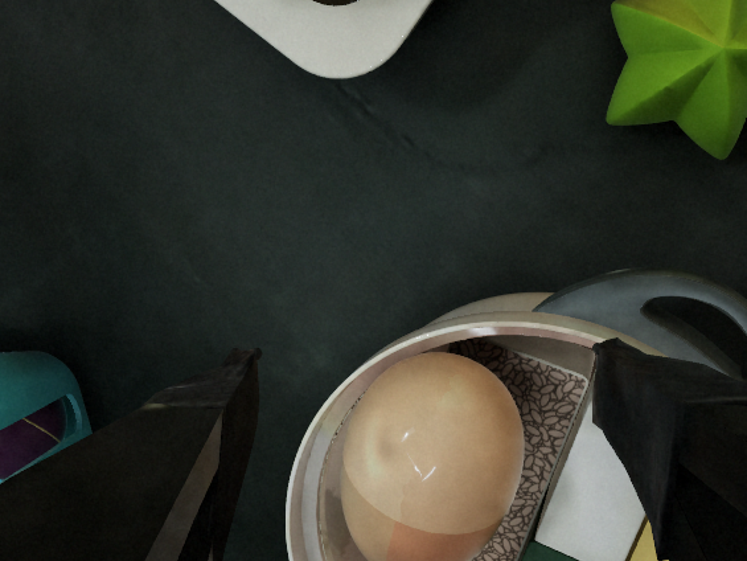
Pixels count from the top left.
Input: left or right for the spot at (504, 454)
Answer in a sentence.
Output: To center on the spot at (504, 454), the arm must translate right.
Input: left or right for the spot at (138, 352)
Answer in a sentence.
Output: To center on the spot at (138, 352), the arm must translate left.
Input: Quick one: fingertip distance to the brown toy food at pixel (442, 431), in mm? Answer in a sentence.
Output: Measured at the fingertips, my distance to the brown toy food at pixel (442, 431) is 50mm.
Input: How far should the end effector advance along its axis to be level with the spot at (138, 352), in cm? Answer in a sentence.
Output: Only counting the approach direction, the spot at (138, 352) is forward of the fingertip plane by 12.2cm.
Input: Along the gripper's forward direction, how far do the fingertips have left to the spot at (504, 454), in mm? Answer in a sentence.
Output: The gripper's remaining advance to be level with the spot at (504, 454) is 29mm.
